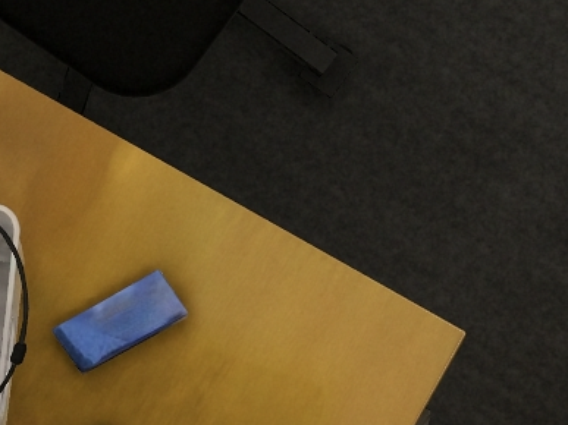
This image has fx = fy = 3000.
Is pixel 75,422 at less than 170 centimeters from the camera?

no

How far apart are pixel 75,422 and pixel 72,305 in real space, point to point?

11 centimeters

Is pixel 203,52 nearer to the point the photo was taken from than the blue rectangular block at pixel 99,323?

no

distance camera pixel 109,223

290 centimeters

How far apart are pixel 112,43 and the blue rectangular block at pixel 99,323 in real space, point to point?

52 centimeters

camera to pixel 25,383 distance pls

287 centimeters

How far is pixel 203,52 away from pixel 109,223?

45 centimeters

Estimate the camera's range to pixel 112,43.

329 centimeters

